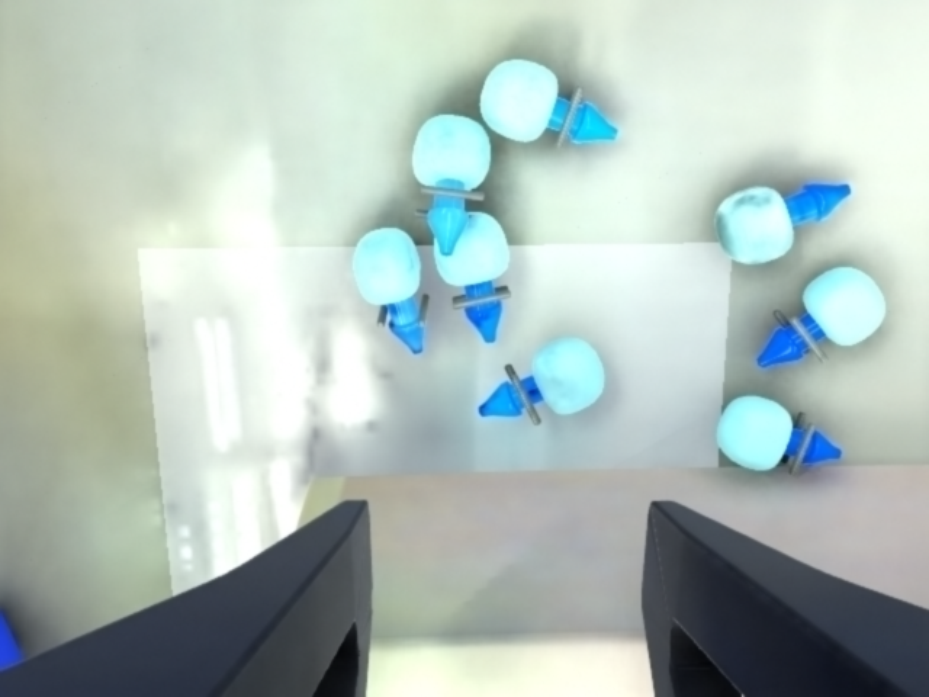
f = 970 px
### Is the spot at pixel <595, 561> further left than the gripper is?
no

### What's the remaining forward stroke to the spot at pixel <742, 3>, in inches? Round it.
3 in

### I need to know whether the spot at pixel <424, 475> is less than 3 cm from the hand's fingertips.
no

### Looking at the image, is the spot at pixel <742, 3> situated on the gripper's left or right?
right

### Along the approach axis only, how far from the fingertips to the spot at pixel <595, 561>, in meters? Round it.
0.03 m

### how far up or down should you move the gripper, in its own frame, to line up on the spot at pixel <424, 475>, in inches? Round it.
1 in down

